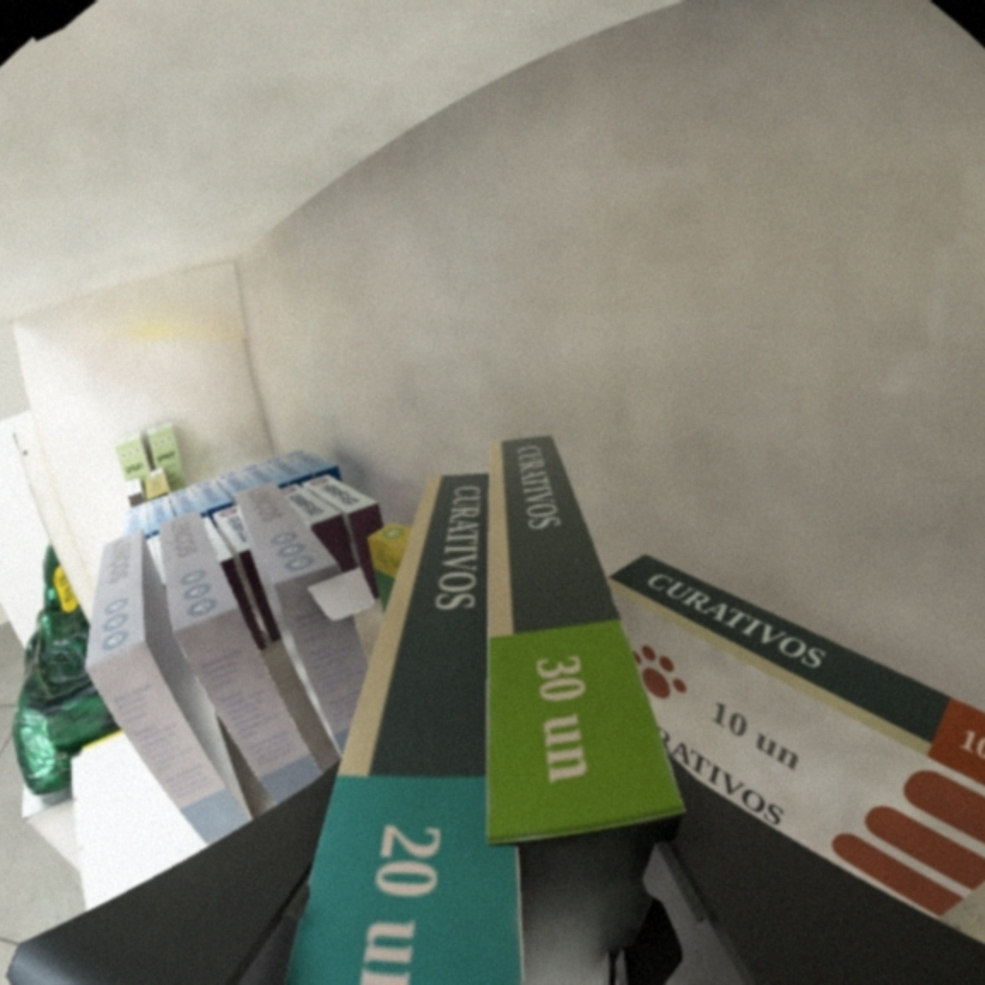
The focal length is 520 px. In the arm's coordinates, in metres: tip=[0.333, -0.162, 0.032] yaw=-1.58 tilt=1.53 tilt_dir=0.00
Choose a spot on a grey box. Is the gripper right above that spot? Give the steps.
Grey box: at (250, 688)
Going straight down, the gripper lands at: (508, 755)
Error right in the image ≈ -0.090 m
Error up in the image ≈ 0.050 m
Image right, in the arm's axes = (cos(yaw), sin(yaw)) = (cos(-1.58), sin(-1.58)) = (-0.009, -1.000)
Image up, in the arm's axes = (-sin(yaw), cos(yaw)) = (1.000, -0.009)
Move = error right × image right + error up × image up = -0.090 × (-0.009, -1.000) + 0.050 × (1.000, -0.009) = (0.051, 0.090) m
New position = tip + move = (0.333, -0.162) + (0.051, 0.090) = (0.384, -0.072) m
Distance to move = √(0.051² + 0.090²) = 0.103 m
Lined up (within 0.02 m)? 0.103 ≥ 0.02, so no
